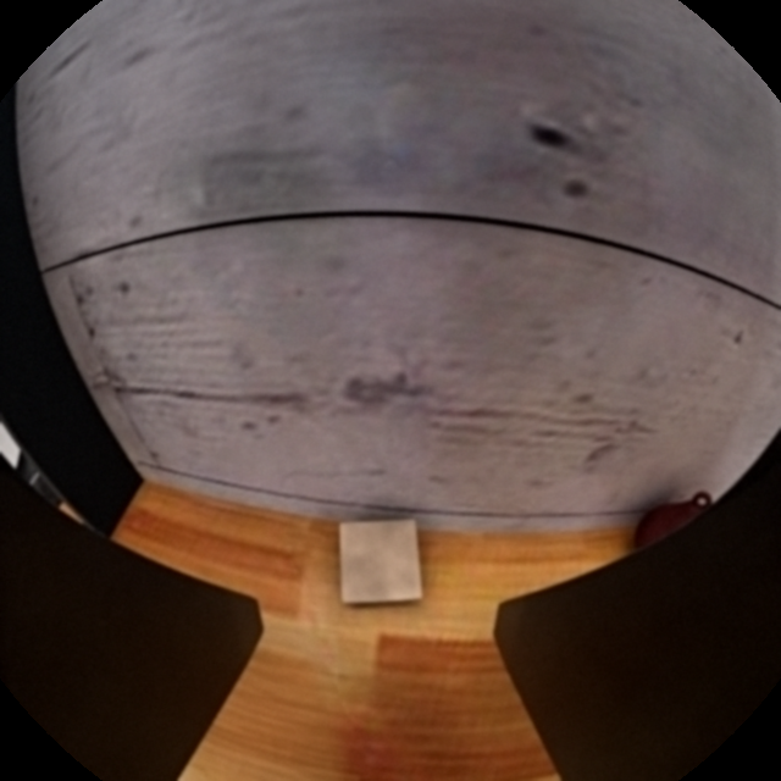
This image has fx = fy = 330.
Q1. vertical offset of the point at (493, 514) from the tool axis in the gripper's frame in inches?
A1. 0.2 inches up.

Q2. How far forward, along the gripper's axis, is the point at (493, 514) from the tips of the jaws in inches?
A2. 2.2 inches.

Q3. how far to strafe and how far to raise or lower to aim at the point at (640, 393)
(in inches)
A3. 3.0 inches right, 2.2 inches up.

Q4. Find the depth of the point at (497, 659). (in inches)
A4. 3.6 inches.

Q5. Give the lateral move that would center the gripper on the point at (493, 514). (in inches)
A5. 1.8 inches right.

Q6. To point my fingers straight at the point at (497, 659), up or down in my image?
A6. Down.

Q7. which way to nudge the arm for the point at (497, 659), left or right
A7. Right.

